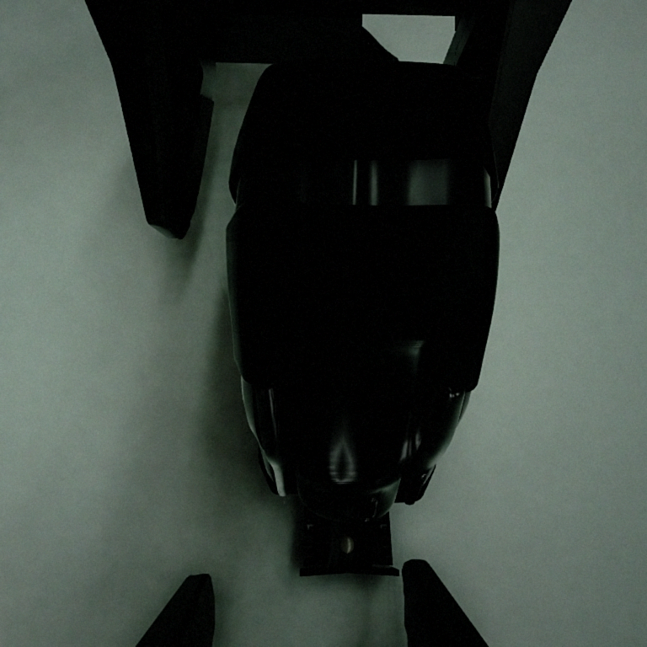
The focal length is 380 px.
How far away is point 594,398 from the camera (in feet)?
0.403

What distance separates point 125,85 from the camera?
8.5cm

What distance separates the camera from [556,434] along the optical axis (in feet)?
0.388

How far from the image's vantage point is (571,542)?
10.6 cm

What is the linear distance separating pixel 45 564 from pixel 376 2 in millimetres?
190

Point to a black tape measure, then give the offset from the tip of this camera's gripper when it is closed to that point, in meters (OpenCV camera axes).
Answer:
[387,232], offset (0.012, -0.072, -0.037)

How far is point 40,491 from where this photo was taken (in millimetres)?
112

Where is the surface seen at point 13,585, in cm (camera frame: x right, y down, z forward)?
(-8.3, 7.0, 10.3)

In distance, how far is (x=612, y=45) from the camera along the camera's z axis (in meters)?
0.200

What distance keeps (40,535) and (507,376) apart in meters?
0.147

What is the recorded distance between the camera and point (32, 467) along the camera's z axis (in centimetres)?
11.5

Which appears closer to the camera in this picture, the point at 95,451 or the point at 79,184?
the point at 95,451

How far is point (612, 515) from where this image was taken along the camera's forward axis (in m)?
0.109

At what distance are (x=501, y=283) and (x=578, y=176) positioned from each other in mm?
67

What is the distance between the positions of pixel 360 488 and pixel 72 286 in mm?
130

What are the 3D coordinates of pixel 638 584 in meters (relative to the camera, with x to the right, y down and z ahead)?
(0.084, 0.069, 0.102)

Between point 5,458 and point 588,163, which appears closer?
point 5,458

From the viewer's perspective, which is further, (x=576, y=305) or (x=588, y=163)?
(x=588, y=163)
